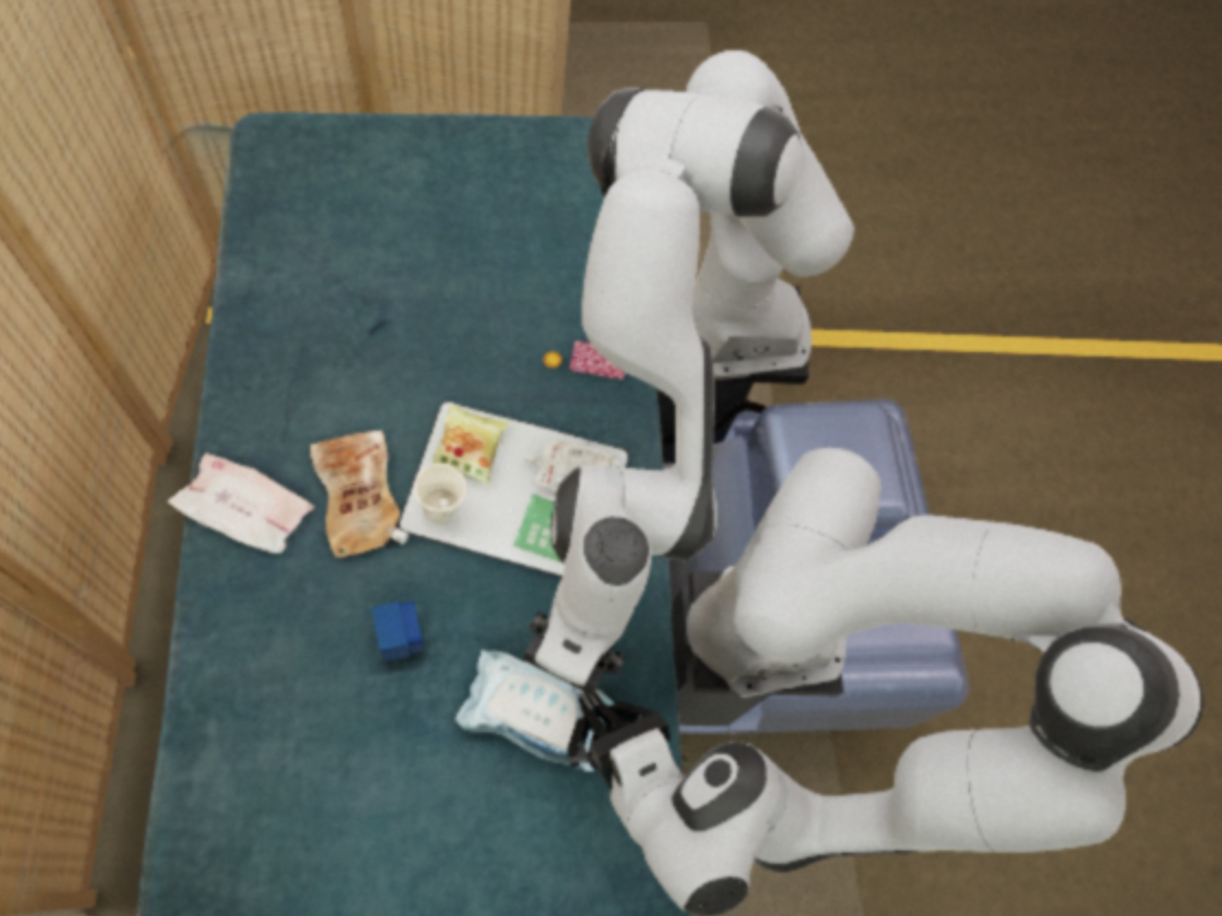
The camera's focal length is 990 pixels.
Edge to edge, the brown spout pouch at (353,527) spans 0.09 meters.
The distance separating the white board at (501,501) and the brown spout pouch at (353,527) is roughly 0.22 meters.
